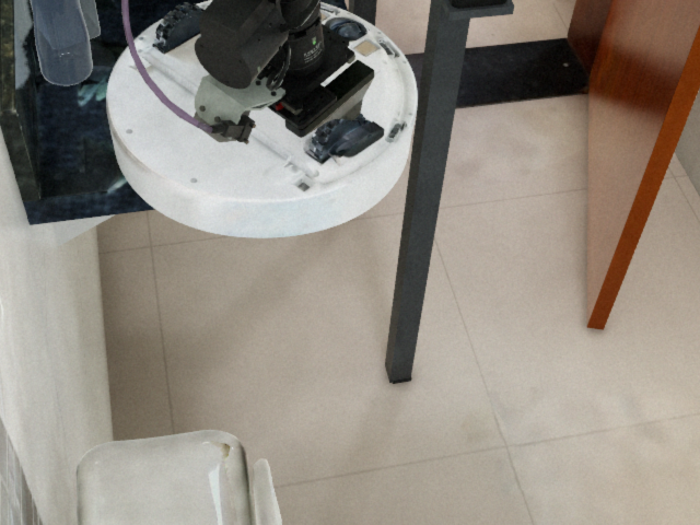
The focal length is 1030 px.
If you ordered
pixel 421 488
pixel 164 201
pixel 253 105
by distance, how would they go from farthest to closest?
pixel 421 488, pixel 164 201, pixel 253 105

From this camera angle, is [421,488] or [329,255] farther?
[329,255]

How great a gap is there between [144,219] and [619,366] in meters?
1.04

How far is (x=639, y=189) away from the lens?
1768mm

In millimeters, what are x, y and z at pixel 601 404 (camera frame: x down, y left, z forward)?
(274, -485, 1982)

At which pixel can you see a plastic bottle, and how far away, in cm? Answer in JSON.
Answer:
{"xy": [58, 26], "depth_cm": 120.9}

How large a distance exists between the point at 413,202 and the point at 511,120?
965 mm

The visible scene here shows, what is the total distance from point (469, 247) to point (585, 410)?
1.464ft

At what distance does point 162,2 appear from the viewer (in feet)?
4.56

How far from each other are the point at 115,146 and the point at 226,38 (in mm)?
371

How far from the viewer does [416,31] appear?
105.44 inches

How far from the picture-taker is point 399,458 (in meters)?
1.89

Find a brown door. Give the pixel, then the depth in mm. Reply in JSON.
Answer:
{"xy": [622, 93], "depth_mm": 2056}

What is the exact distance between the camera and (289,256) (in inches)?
85.95

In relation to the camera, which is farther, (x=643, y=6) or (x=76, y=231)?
(x=643, y=6)

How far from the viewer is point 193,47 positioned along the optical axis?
1214mm

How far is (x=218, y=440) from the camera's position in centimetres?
101.7

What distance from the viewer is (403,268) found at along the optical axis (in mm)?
1732

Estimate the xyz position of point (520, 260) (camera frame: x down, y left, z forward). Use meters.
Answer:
(-0.003, -0.364, 2.201)
